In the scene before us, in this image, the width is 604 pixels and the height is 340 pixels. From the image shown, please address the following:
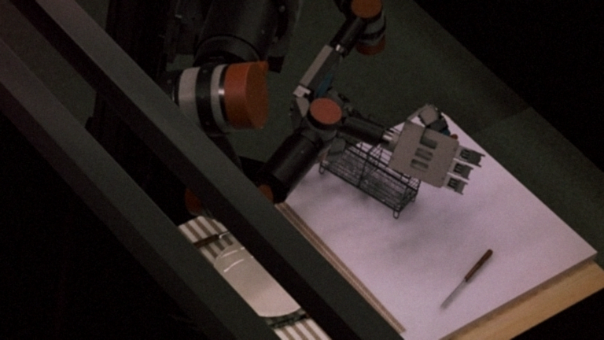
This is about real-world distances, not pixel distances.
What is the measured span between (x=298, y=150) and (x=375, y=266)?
1.061ft

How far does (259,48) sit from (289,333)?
58.5 cm

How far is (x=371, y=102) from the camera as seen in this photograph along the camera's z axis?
19.181ft

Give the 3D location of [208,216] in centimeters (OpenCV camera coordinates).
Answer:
(-18.1, 8.9, 425.9)

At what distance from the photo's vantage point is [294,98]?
452.1cm

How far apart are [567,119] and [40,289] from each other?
3192 millimetres

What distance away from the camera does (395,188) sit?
462.2 centimetres

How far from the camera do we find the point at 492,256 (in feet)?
14.863

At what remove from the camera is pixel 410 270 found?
14.644ft

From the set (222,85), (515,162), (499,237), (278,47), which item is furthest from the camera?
(515,162)

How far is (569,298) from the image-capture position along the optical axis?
451.0cm

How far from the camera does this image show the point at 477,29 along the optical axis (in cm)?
576.9

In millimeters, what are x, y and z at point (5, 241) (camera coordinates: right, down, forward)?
(-346, 83, 2586)

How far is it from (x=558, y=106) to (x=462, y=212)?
1103 mm

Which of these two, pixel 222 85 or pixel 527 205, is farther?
pixel 527 205

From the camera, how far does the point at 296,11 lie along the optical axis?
4.280 m

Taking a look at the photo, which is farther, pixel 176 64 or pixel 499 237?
pixel 176 64
